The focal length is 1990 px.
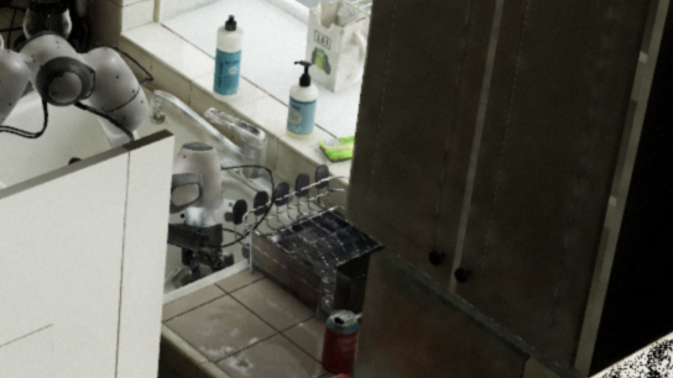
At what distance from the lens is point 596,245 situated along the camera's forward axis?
3.28 m

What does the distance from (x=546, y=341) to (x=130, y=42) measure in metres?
1.77

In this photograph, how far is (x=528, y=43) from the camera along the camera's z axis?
127.32 inches

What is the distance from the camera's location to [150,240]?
8.026ft

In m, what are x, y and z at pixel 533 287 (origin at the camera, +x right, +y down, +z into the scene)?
(0.336, 0.167, 3.406)

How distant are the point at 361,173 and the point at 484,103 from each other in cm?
36.6

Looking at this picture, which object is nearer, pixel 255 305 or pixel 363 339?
pixel 363 339

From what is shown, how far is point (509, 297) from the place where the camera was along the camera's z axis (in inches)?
136.23

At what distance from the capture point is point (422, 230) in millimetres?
3575

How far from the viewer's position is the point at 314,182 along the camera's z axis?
4364 mm

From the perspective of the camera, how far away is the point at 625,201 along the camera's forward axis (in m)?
3.24

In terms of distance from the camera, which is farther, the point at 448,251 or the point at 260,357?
the point at 260,357

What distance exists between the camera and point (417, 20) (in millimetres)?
3412

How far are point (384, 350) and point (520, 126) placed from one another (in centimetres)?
70.2

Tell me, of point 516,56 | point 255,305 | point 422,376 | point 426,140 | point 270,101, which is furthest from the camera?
point 270,101

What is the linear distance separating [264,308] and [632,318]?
945 millimetres

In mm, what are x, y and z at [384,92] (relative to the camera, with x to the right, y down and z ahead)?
(85, -173, 3535)

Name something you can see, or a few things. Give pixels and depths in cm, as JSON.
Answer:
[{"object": "grey dish rack", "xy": [283, 264], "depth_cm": 410.5}, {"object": "dark panel", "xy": [448, 377], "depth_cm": 371.8}]
